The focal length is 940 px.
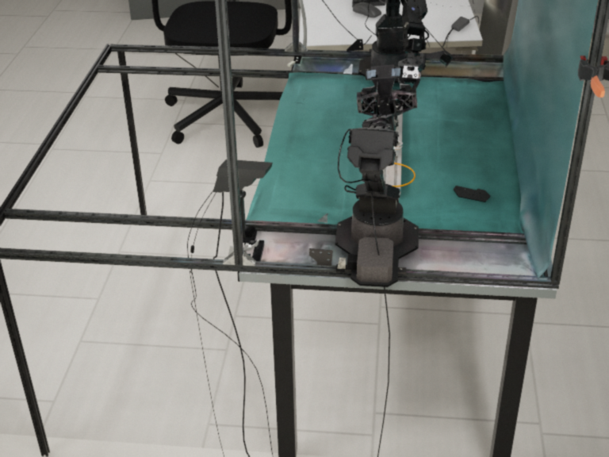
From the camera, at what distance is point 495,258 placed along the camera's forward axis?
2.30m

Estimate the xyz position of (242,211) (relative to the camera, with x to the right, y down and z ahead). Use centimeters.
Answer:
(-15.4, -4.2, 231.8)

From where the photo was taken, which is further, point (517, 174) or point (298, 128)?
point (298, 128)

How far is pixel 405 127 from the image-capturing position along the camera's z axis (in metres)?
2.82

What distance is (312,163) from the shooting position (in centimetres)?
266.4

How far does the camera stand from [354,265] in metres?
2.20

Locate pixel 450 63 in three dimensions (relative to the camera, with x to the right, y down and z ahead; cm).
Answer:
(49.5, -55.7, 317.1)

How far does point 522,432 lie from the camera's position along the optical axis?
2803 mm

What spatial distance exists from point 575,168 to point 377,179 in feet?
1.39

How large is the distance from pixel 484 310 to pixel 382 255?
1.18 m

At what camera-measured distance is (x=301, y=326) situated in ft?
10.50

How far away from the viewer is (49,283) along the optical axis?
11.195 feet

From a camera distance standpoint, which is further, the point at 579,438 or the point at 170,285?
the point at 170,285

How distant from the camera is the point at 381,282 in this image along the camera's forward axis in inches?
85.62

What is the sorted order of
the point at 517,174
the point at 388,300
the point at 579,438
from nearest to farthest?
the point at 517,174, the point at 579,438, the point at 388,300

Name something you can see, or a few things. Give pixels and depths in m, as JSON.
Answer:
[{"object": "plate", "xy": [473, 193], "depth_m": 2.520}]

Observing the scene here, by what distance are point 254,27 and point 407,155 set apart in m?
1.60

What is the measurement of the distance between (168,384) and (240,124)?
1682 millimetres
